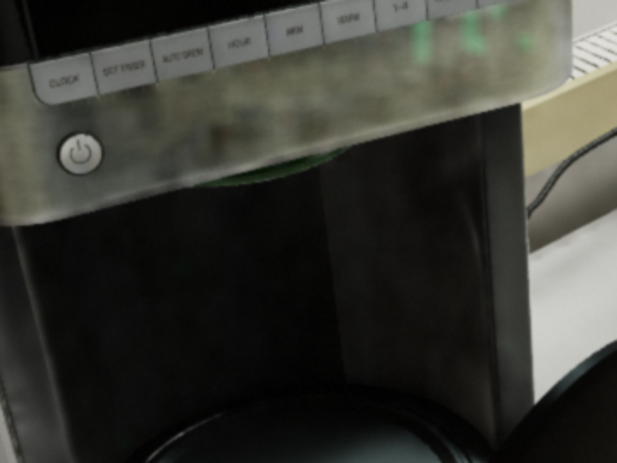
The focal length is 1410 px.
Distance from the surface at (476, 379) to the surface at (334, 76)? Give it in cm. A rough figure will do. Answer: 21 cm
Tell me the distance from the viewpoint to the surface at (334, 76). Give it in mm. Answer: 411 mm
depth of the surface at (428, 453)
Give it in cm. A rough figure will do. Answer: 58 cm
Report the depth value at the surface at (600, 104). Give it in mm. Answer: 1031 mm
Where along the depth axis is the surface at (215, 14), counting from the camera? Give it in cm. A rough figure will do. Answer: 39 cm
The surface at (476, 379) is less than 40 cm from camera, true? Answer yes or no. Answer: no
